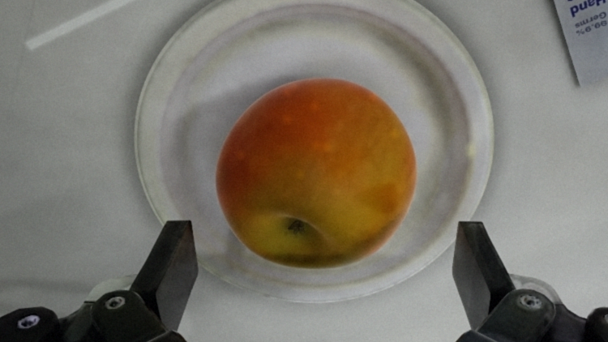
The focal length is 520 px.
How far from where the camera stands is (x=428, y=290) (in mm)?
268

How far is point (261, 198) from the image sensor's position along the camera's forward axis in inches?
6.79

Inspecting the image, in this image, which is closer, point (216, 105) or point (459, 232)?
point (459, 232)

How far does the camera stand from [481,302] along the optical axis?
0.451ft

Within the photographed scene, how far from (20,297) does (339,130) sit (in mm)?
210

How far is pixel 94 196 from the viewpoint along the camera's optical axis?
0.248 m

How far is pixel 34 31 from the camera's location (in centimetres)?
21.4

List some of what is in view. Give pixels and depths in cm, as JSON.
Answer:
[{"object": "red apple", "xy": [323, 168], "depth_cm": 16.6}]

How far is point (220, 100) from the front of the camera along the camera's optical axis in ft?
0.732

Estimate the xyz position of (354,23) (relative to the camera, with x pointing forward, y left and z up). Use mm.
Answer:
(205, -20, 58)

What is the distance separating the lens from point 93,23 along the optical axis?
21.2 cm

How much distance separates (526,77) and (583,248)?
0.326 ft

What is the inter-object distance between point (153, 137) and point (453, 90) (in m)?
0.123

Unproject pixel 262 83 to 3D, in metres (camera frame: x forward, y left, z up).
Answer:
(0.219, 0.017, 0.037)

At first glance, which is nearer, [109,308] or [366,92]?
[109,308]

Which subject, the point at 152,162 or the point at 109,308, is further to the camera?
the point at 152,162

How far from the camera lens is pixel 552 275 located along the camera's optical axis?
0.261 m

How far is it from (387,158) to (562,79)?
9.7 cm
